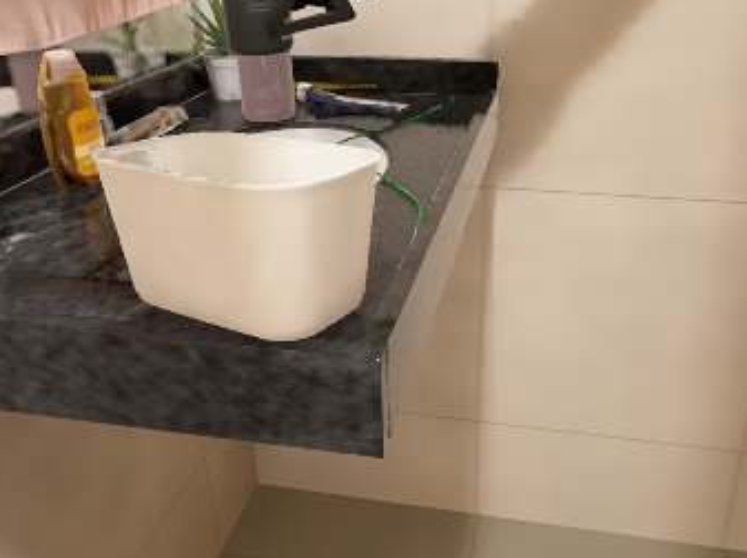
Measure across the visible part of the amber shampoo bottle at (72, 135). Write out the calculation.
Actual span ≈ 11.1 cm
Edge pixels: (61, 82), (83, 188)
Span in pixels = √((83 − 61)² + (188 − 82)²) = 108 px
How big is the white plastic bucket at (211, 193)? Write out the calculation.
Actual span ≈ 17.2 cm
Edge pixels: (113, 220), (367, 249)
Span in pixels = √((367 − 113)² + (249 − 220)²) = 256 px
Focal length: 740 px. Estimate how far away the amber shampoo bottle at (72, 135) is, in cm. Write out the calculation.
Depth = focal length × actual span / span in pixels = 740 × 11.1 / 108 = 76.1 cm
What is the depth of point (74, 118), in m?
0.76
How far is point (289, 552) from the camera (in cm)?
146.0
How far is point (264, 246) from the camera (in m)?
0.45
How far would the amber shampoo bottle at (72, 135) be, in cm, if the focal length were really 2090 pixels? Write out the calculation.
Depth = focal length × actual span / span in pixels = 2090 × 11.1 / 108 = 214.8 cm
